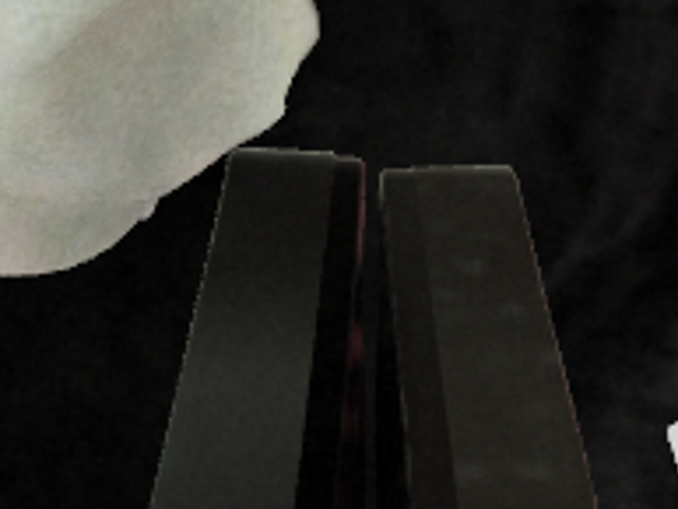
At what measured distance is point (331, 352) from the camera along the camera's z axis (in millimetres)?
66

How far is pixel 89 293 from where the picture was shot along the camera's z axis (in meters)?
0.309

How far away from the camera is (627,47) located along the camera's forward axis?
285 millimetres

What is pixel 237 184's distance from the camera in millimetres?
76

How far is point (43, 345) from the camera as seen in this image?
0.314 meters

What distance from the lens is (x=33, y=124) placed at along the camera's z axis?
0.815ft
